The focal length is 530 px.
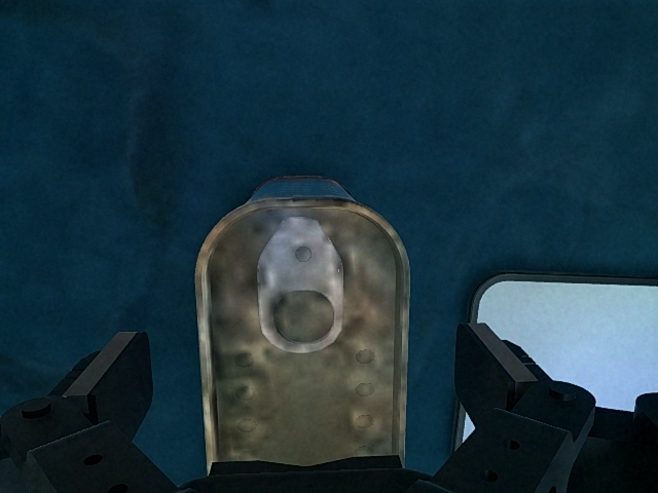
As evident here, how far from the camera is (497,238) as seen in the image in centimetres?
21.5

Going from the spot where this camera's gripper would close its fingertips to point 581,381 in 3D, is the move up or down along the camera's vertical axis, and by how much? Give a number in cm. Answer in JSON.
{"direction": "down", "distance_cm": 2.8}

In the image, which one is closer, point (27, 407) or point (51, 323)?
point (27, 407)

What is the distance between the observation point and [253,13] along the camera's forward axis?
0.624 ft

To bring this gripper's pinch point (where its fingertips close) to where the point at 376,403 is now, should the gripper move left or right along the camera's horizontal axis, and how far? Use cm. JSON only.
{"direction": "right", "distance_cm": 1.9}

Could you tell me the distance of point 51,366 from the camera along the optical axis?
216 millimetres

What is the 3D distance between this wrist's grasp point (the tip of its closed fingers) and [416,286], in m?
0.08

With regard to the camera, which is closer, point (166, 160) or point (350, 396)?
point (350, 396)

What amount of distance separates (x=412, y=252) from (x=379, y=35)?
8.4 centimetres

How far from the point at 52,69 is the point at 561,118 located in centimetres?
19.1

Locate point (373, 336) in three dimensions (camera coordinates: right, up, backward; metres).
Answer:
(0.011, -0.022, -0.130)

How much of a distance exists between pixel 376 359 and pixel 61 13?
0.536 ft

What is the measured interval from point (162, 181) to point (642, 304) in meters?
0.20

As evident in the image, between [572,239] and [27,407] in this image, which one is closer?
[27,407]

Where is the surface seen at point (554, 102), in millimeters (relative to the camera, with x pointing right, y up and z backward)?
(87, 56, -204)

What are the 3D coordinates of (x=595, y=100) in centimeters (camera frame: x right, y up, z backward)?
(10.3, 5.7, -20.4)

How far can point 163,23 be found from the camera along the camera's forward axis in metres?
0.19

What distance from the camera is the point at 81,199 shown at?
0.20 meters

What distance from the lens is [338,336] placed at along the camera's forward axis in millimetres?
130

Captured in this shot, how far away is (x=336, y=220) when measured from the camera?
12.4 cm

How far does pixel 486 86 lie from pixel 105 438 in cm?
17.7

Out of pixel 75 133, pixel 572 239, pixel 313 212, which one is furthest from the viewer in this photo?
pixel 572 239

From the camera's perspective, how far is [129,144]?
7.79 inches

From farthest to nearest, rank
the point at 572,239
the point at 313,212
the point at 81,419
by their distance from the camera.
the point at 572,239
the point at 313,212
the point at 81,419

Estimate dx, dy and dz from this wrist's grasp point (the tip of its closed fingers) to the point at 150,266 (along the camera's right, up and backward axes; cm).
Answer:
(-6.4, 2.2, -5.6)

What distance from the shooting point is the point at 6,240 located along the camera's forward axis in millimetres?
203

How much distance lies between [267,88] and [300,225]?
0.09 meters
